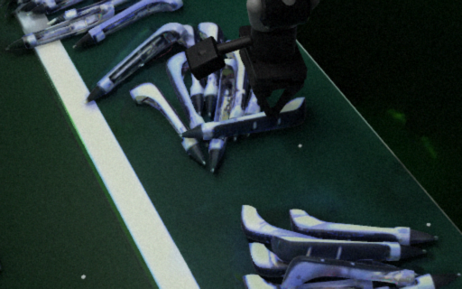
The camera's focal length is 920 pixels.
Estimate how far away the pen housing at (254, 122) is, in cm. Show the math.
Actual span ≈ 14.9 cm
Edge pixels: (198, 138), (305, 109)
Span in pixels = √((305 − 198)² + (138 − 109)²) = 111 px
Depth = focal length × actual span ÷ span in pixels = 920 × 14.9 ÷ 111 = 123.5 cm
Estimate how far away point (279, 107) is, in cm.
120.6
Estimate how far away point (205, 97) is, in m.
1.301
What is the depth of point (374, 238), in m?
1.103
